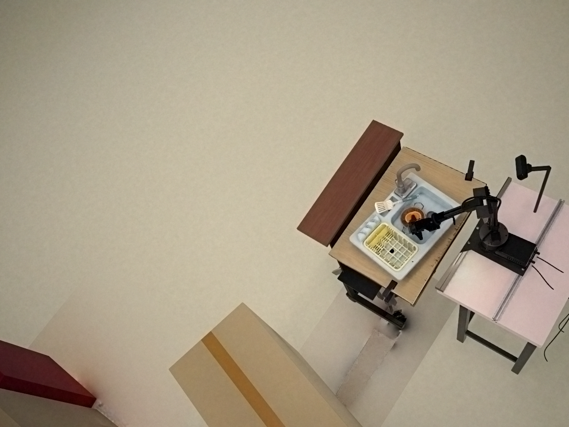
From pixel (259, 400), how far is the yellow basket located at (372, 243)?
0.74 m

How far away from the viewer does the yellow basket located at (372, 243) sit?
2.24 m

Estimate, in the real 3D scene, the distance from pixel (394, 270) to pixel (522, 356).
0.71 m

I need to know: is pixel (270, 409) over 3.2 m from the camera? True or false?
False

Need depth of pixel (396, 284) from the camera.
2.22 m

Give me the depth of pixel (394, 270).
2.16 m

